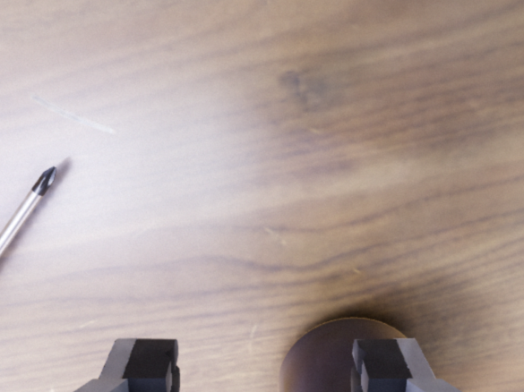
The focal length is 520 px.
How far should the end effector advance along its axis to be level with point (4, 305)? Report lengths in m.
Roughly 0.115 m ahead of the tips.
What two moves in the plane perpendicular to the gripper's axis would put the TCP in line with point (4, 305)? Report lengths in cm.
Move 12.8 cm left and 5.5 cm down.
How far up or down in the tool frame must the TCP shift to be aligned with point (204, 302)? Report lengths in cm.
Move 5.3 cm down.
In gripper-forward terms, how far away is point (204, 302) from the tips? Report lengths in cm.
Around 11.6 cm forward.
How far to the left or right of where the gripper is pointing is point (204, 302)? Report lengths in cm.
2.8 cm left, approximately.
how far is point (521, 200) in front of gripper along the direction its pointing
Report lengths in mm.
Close to 118 mm.
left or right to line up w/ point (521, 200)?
Right, judging by the image.
